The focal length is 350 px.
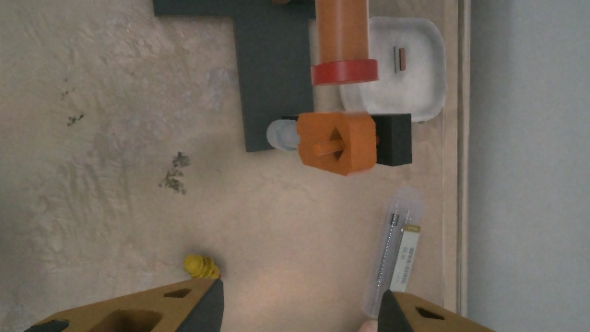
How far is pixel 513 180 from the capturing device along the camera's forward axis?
0.39 metres

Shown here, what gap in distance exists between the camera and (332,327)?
0.34 m

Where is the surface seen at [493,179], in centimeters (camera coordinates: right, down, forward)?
(23.2, 1.6, 41.0)

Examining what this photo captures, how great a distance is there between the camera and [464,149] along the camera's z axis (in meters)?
0.41

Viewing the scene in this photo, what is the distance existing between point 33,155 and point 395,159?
0.22 m

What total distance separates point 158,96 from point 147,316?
20.7 centimetres

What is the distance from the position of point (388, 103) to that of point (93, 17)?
223 mm

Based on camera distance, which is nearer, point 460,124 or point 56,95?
point 56,95

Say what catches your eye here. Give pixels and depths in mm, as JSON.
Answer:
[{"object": "panel assembly", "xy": [345, 51], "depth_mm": 123}]

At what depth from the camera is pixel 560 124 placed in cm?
34.1

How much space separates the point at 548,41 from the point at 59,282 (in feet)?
1.53

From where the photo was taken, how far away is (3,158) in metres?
0.22

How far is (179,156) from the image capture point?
0.26 metres

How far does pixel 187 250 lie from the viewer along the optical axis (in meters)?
0.27

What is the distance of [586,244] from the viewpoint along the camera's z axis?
0.33 m

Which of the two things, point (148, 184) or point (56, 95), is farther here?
point (148, 184)

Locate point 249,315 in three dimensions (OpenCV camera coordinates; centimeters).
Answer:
(-3.9, 12.9, 30.3)

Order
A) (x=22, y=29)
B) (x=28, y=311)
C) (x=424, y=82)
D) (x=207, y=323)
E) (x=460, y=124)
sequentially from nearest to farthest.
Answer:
(x=207, y=323), (x=22, y=29), (x=28, y=311), (x=424, y=82), (x=460, y=124)
